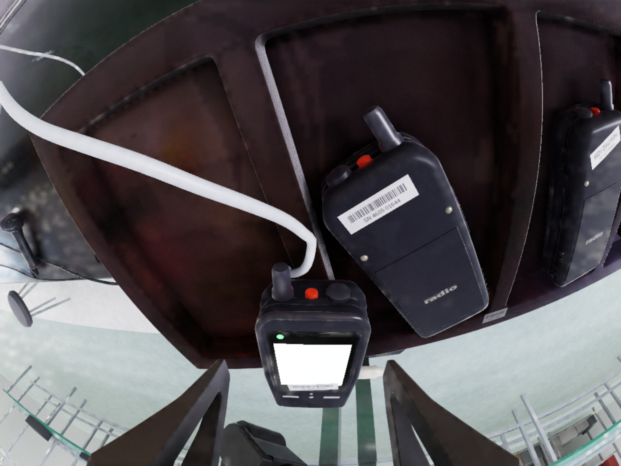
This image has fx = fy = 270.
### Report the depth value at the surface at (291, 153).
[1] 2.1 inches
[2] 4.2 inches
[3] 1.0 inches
2

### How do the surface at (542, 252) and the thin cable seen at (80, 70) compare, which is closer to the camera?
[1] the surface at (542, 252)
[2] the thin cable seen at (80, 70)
1

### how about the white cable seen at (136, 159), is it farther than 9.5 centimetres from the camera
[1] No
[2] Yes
1

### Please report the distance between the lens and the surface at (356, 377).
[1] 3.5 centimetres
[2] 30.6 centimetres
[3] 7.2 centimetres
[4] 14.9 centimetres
4

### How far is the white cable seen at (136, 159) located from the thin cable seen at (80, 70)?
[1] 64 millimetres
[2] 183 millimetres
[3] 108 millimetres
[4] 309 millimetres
4

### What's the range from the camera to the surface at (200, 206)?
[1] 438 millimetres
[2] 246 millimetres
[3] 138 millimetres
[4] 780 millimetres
3

